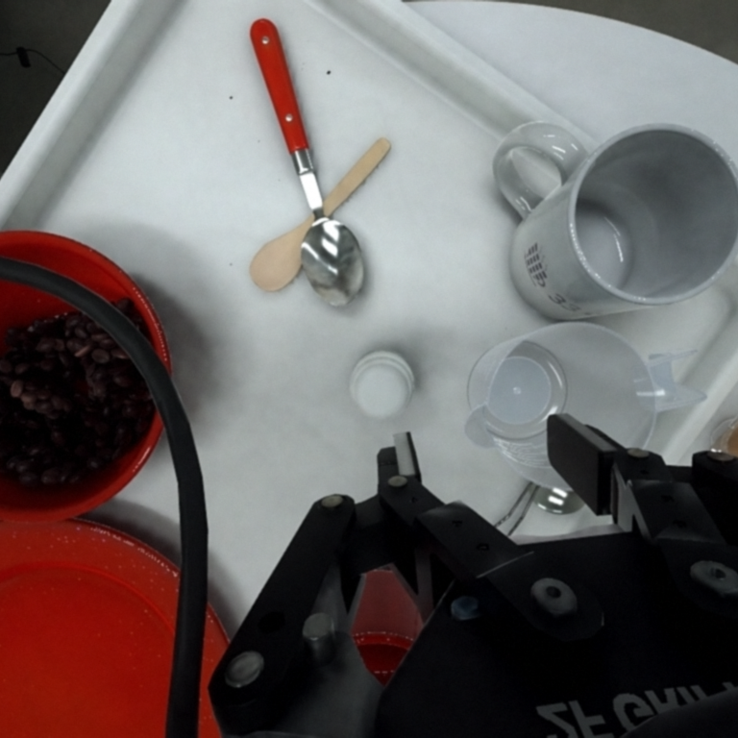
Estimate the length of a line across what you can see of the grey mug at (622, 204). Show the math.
Actual size ≈ 7.8 cm
Edges: (612, 136), (639, 309)
Size in pixels = sqrt((639 - 612)^2 + (309 - 136)^2) = 175 px
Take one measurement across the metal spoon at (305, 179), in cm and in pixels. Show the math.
Actual size ≈ 18.8 cm
Edges: (253, 23), (347, 304)
Size in pixels = sqrt((347 - 253)^2 + (304 - 23)^2) = 296 px
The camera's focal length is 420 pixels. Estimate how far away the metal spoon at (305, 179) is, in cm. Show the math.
Distance = focal length * actual size / size in pixels = 420 * 18.8 / 296 = 26.7 cm
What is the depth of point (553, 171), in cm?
28.0
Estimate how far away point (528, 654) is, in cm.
6.4
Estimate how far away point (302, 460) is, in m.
0.291
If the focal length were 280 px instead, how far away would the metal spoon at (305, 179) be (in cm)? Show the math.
Distance = focal length * actual size / size in pixels = 280 * 18.8 / 296 = 17.8 cm
